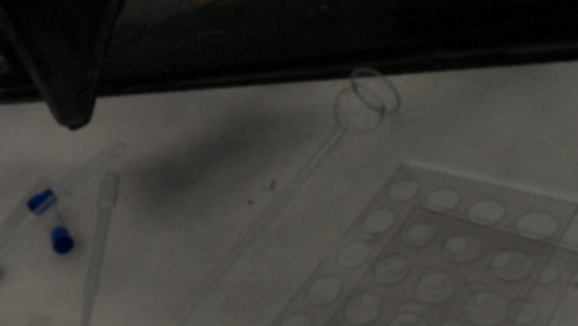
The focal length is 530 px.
How far off is the blue capped clear tube at [2, 246] from whoever took this picture? No need to be exact.
=> 35 cm
Given pixel [575, 17] and pixel [271, 105], return the one closer to the camera.
=> Pixel [575, 17]
Which has the lower depth value, the clear long stem funnel at [360, 98] or pixel [222, 38]?
=> The clear long stem funnel at [360, 98]
Which is at less depth: pixel [129, 49] or the clear dropper at [100, 235]?
=> The clear dropper at [100, 235]
Which has the lower depth value, pixel [69, 155] or pixel [236, 149]?
=> Pixel [236, 149]
Pixel [139, 180]: more than 69 cm from the lens or not?
=> No
The clear long stem funnel at [360, 98] and the blue capped clear tube at [2, 246]: distance? No need to be exact.
=> 25 cm
How far are the clear dropper at [100, 235] and pixel [129, 49] from each other? No need to be exact.
=> 34 cm
